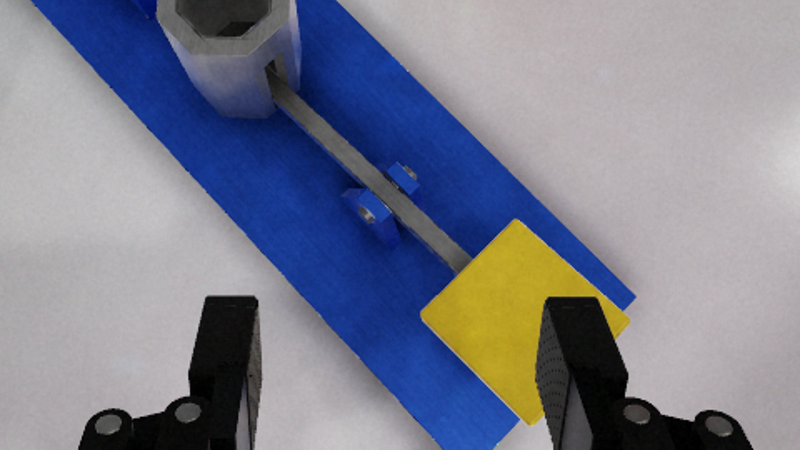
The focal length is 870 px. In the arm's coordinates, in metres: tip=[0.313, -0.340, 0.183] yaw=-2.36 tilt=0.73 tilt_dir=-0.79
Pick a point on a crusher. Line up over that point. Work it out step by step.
Crusher: at (164, 7)
Where the gripper would land: (371, 343)
Offset right in the picture ~ -0.057 m
Offset up in the picture ~ 0.085 m
Picture right, in the arm's axes = (cos(yaw), sin(yaw)) = (cos(-2.36), sin(-2.36)) = (-0.710, -0.704)
Picture up, in the arm's axes = (-sin(yaw), cos(yaw)) = (0.704, -0.710)
Move = offset right * picture right + offset up * picture up = -0.057 * (-0.710, -0.704) + 0.085 * (0.704, -0.710) = (0.100, -0.020) m
Target = tip + move = (0.313, -0.340) + (0.100, -0.020) = (0.413, -0.360) m
Length of the move = sqrt(0.100**2 + (-0.020)**2) = 0.102 m
Lined up to begin with (within 0.02 m)? 0.102 >= 0.02, so no
